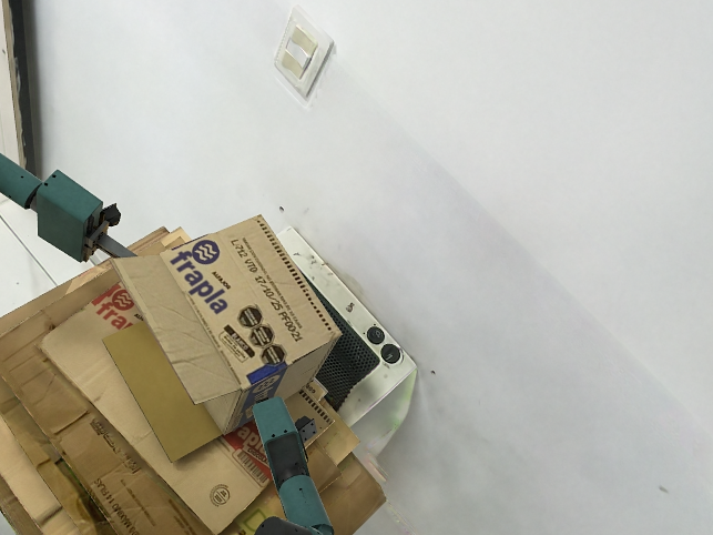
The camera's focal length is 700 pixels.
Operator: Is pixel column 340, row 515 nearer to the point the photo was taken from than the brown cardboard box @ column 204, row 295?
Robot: No.
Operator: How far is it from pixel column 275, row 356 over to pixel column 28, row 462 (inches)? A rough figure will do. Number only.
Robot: 17
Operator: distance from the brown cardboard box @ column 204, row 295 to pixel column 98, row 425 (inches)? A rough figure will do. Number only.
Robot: 12
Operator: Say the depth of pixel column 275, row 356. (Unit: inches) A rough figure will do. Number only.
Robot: 38
